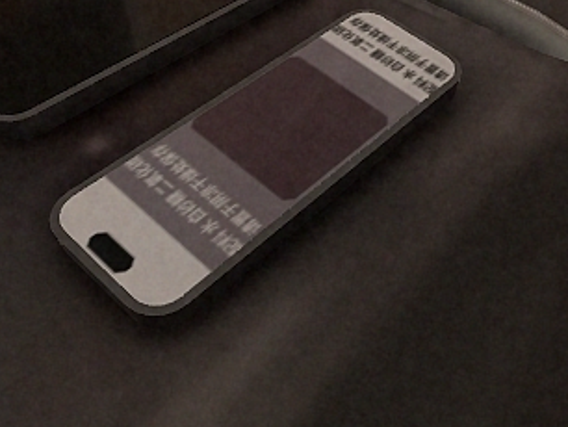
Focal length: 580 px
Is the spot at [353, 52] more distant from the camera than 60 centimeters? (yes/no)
No.

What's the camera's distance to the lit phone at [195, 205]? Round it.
Looks like 19 centimeters.

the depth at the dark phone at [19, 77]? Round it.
Roughly 22 centimeters.

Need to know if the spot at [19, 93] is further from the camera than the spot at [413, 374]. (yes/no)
Yes.

